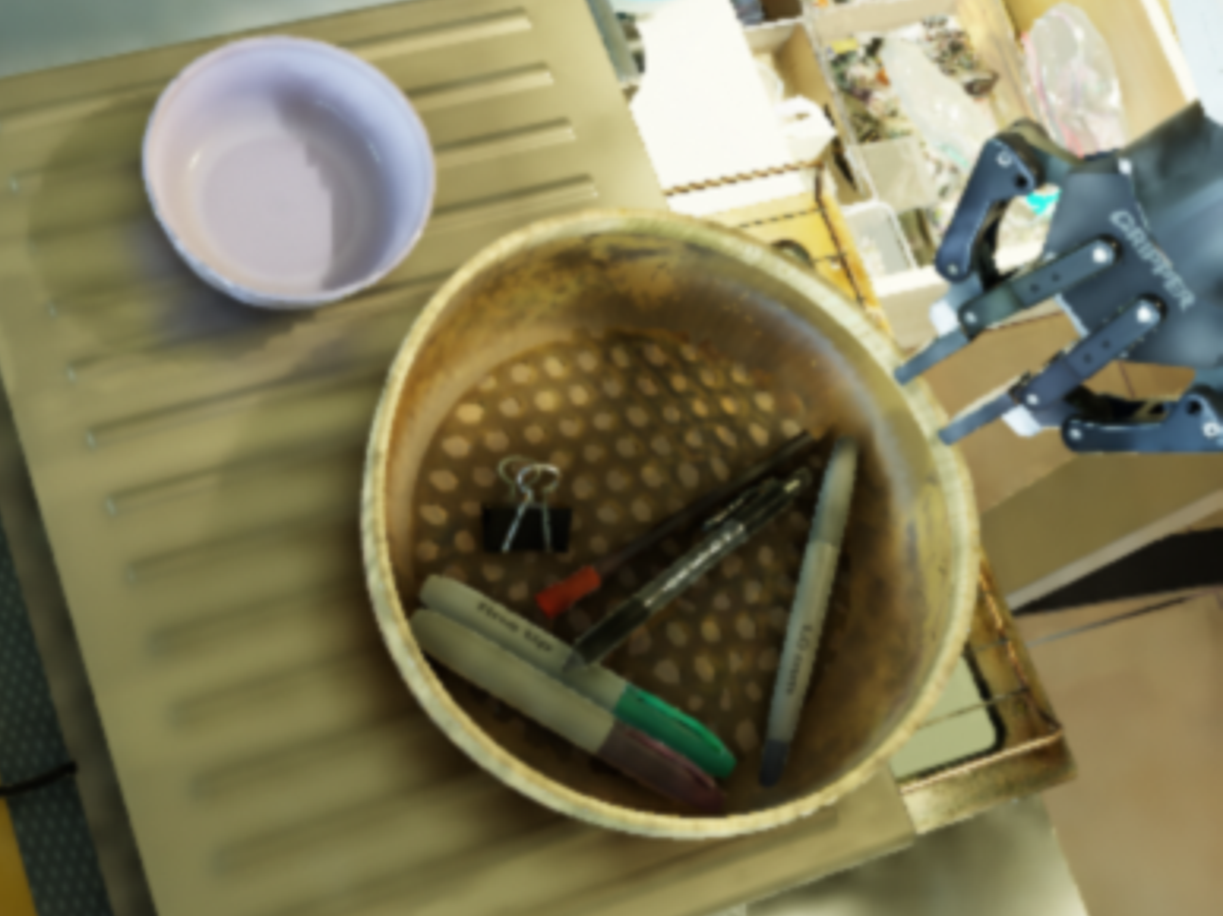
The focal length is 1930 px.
- grip width for the pale purple bowl located at (339,153): 114 millimetres
